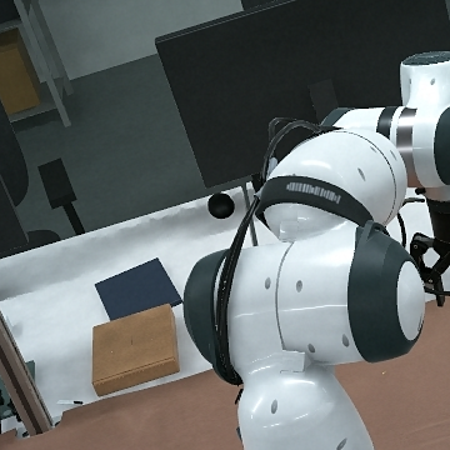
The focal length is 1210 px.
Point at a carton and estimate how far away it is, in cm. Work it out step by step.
Location: (116, 355)
Endpoints: (92, 363), (177, 336)
Size in pixels = sqrt((177 - 92)**2 + (363 - 336)**2) = 89 px
Physical size ~ 16.8 cm
Distance = focal length * physical size / size in pixels = 1210 * 16.8 / 89 = 228.4 cm
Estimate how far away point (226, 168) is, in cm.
259.9
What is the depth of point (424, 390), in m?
2.033
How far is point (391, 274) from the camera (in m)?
1.010
